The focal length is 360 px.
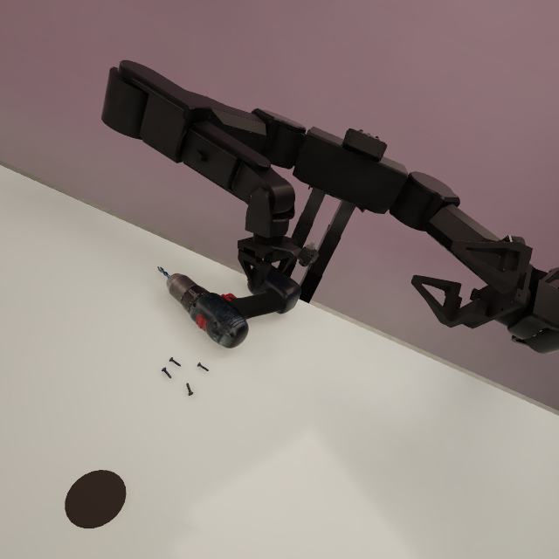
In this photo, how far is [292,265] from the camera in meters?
1.17

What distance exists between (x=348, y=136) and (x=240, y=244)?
357mm

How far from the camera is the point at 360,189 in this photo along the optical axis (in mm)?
894

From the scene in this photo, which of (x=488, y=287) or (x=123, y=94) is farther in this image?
(x=123, y=94)

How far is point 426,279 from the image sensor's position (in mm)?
538

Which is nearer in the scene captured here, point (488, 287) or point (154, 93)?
point (488, 287)

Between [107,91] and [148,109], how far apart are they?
0.276 feet

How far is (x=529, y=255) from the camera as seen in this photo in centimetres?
42.8

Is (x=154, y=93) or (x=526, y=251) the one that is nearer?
(x=526, y=251)

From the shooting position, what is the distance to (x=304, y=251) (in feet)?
2.01

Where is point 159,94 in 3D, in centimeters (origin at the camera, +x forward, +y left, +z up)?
(60.8, 20.1, 30.9)

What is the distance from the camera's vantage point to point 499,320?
0.48m

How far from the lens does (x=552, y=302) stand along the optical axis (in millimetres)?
448

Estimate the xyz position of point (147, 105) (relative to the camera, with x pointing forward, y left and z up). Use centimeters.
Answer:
(62.2, 22.6, 29.8)

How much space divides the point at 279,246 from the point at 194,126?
25.5 centimetres

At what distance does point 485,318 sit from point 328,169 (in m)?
0.54

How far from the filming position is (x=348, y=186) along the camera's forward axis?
896 mm

